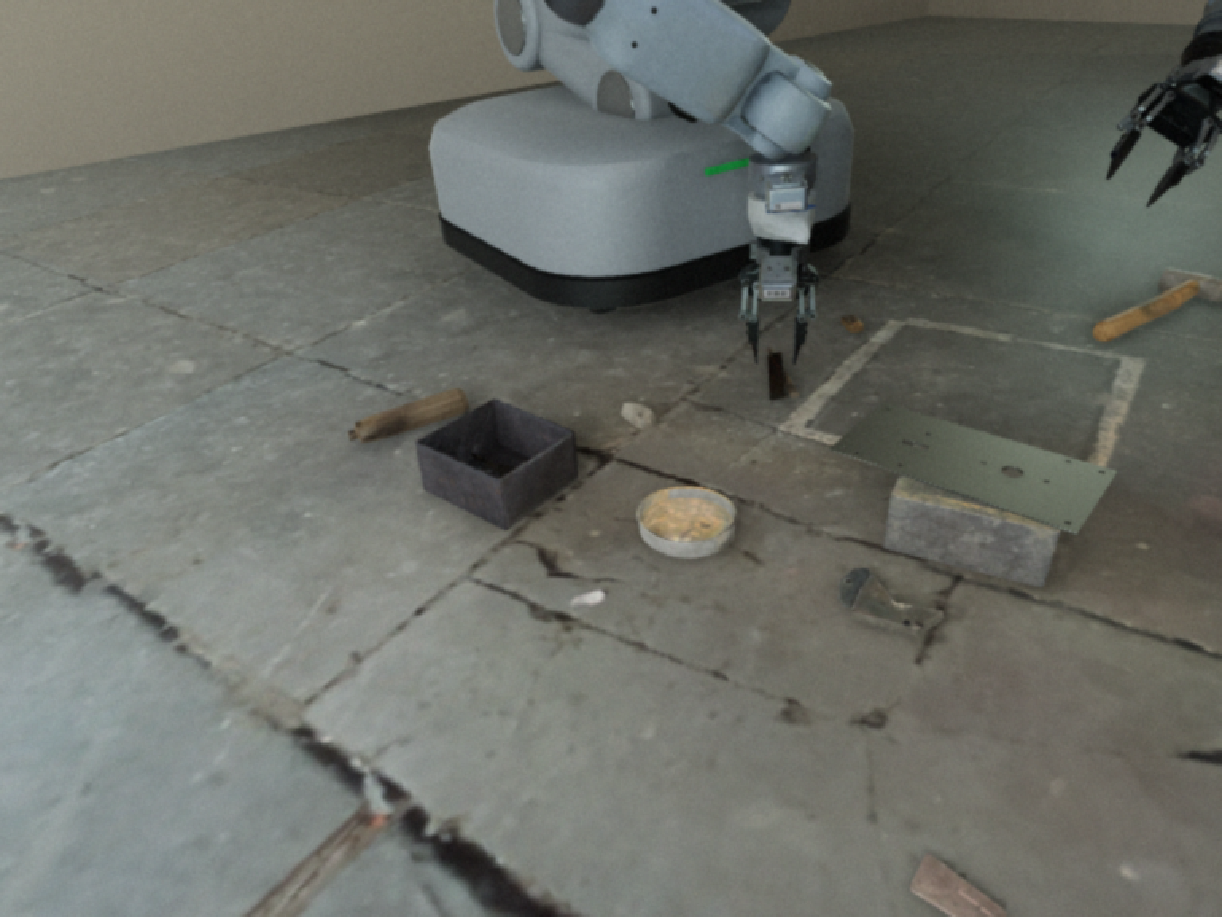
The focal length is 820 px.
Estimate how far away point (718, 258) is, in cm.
118.4
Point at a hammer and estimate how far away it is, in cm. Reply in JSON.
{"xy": [1181, 282], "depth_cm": 115.6}
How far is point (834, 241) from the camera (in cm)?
130.1
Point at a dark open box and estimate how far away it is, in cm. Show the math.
Position in the image: (506, 425)
Endpoints: (437, 429), (561, 491)
Span in the image = √((561 - 437)² + (491 - 429)²) = 139 px
Real span ≈ 15.0 cm
Distance = focal length · real span / span in the image = 820 · 15.0 / 139 = 88.5 cm
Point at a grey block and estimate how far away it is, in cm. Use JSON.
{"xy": [930, 511], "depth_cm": 71.4}
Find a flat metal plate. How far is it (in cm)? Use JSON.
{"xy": [1031, 492], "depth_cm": 70.8}
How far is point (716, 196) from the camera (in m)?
1.140
